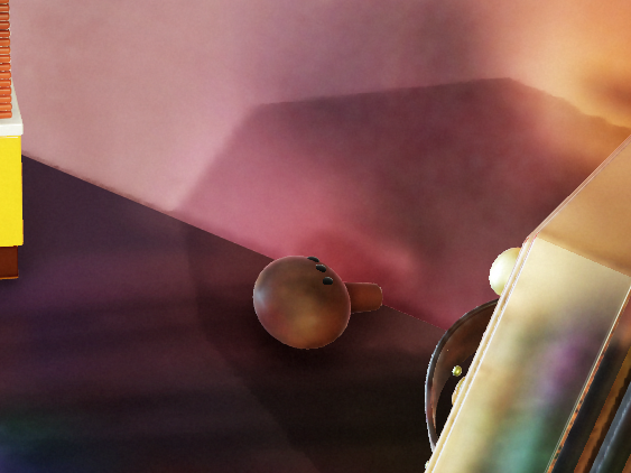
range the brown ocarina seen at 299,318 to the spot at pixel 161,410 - 2.7 in
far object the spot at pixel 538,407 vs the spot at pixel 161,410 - the spot at pixel 161,410
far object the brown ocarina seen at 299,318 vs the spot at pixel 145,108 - the spot at pixel 145,108
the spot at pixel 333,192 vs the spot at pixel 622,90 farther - the spot at pixel 333,192
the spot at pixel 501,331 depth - 13.9 in
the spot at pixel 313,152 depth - 22.8 in
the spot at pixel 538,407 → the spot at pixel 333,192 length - 9.9 in
